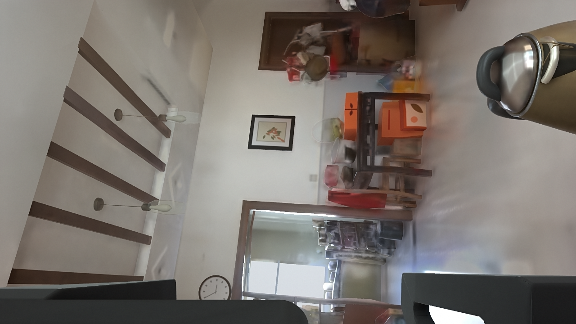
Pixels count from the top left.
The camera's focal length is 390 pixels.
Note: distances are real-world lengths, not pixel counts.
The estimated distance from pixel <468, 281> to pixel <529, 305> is 0.02 m.
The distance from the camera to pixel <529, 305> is 0.08 m.
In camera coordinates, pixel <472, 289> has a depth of 0.10 m.
